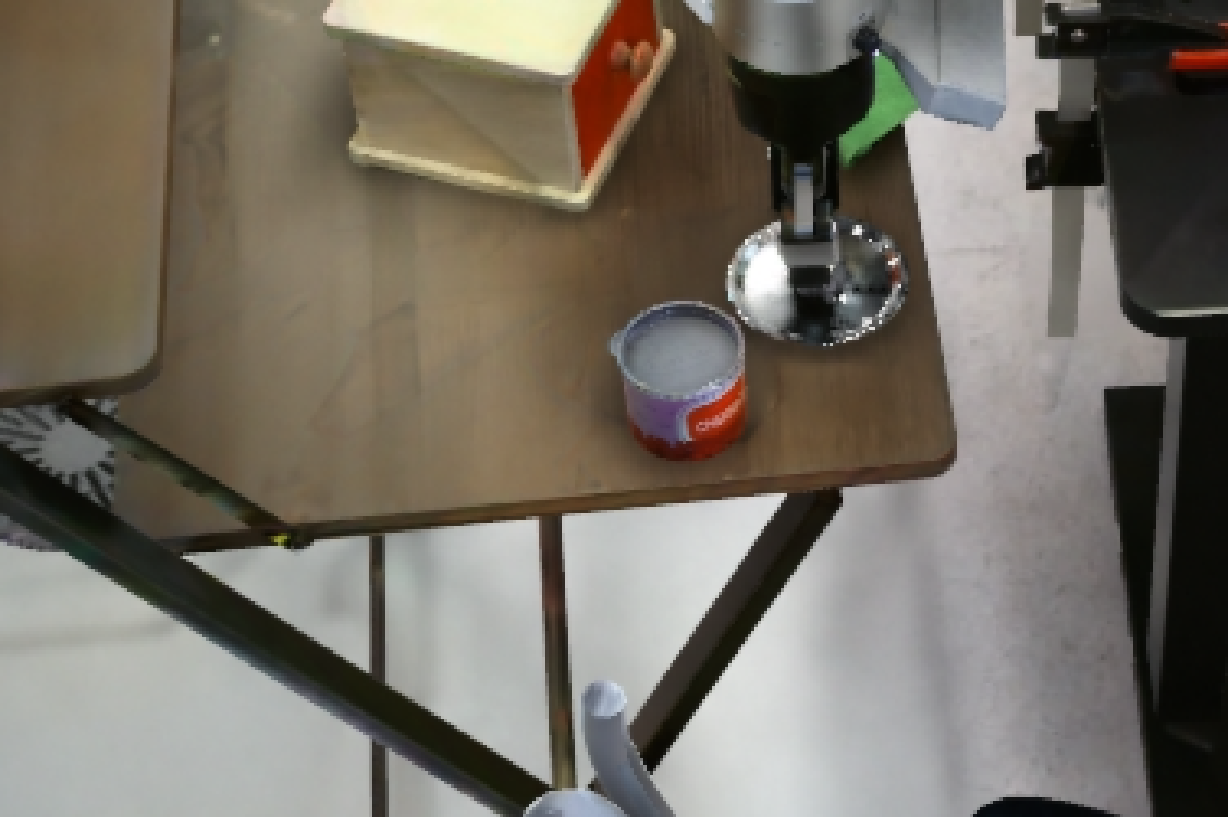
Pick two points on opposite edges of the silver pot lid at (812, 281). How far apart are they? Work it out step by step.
Actual size ≈ 9.7 cm
Edge pixels: (728, 281), (907, 281)
Size in pixels = 907 − 728 = 179 px
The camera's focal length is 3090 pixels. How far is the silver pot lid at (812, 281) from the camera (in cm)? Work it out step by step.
Distance from the camera = focal length × actual size / size in pixels = 3090 × 9.7 / 179 = 167.4 cm
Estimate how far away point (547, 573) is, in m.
2.022
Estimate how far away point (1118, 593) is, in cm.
241.6
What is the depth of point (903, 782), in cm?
232.3
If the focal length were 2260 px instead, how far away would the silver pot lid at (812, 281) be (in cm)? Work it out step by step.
Distance from the camera = focal length × actual size / size in pixels = 2260 × 9.7 / 179 = 122.5 cm
